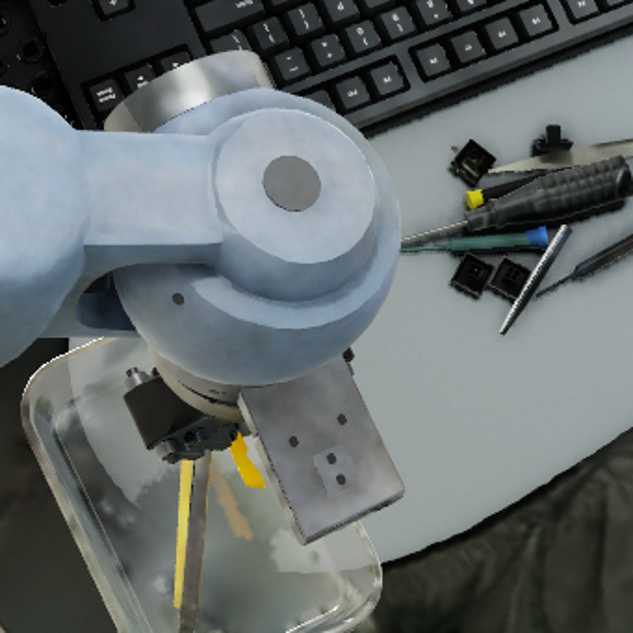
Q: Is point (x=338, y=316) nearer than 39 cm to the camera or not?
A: no
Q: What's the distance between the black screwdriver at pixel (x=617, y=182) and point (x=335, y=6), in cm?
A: I'd say 16.4 cm.
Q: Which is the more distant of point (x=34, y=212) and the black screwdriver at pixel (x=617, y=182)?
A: The black screwdriver at pixel (x=617, y=182), it's more distant.
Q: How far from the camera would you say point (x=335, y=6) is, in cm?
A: Somewhere near 120.2 cm.
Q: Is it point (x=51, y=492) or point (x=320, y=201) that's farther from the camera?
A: Point (x=51, y=492) sits farther back.
